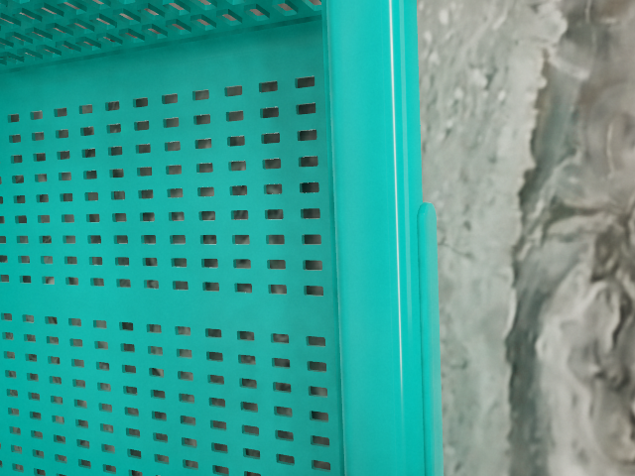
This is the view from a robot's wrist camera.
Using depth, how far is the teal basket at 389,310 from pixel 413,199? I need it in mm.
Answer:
Looks like 19 millimetres.
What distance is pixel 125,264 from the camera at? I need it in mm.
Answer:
The depth is 286 millimetres.
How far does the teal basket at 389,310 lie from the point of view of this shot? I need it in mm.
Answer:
116 millimetres, roughly.
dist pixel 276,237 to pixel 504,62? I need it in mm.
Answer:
My estimate is 99 millimetres.
